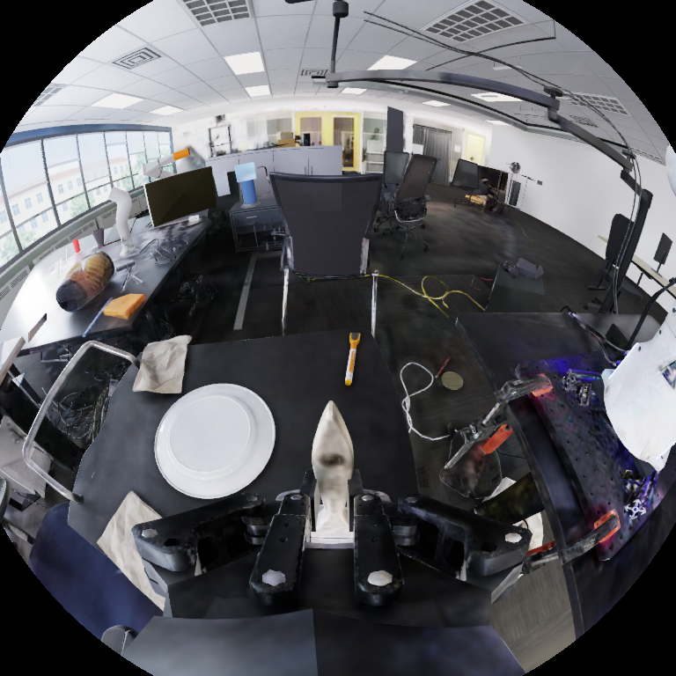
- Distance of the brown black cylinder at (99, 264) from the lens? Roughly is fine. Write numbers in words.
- Ninety-four centimetres
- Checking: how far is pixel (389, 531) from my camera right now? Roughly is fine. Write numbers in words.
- Seven centimetres
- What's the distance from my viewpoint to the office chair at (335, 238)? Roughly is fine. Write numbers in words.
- One hundred nine centimetres
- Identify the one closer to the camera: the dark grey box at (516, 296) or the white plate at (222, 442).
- The white plate
